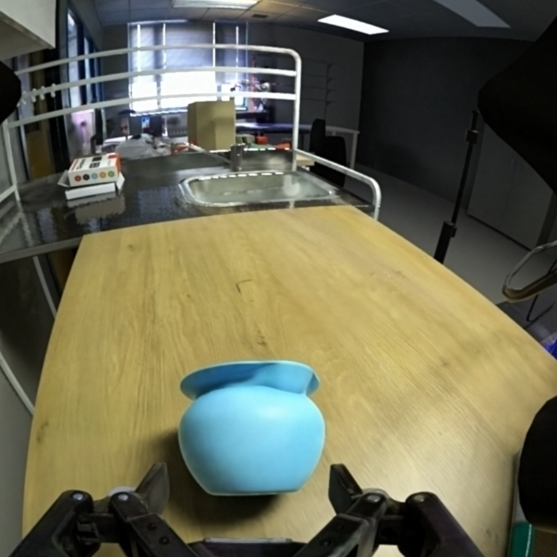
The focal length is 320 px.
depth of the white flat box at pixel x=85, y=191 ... 86.0 cm
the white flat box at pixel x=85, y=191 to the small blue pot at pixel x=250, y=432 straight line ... 98.2 cm
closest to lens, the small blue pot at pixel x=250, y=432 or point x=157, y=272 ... the small blue pot at pixel x=250, y=432
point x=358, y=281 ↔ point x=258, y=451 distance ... 36.5 cm
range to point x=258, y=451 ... 15.5 cm
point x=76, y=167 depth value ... 84.4 cm
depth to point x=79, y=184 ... 84.8 cm
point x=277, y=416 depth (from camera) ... 16.6 cm
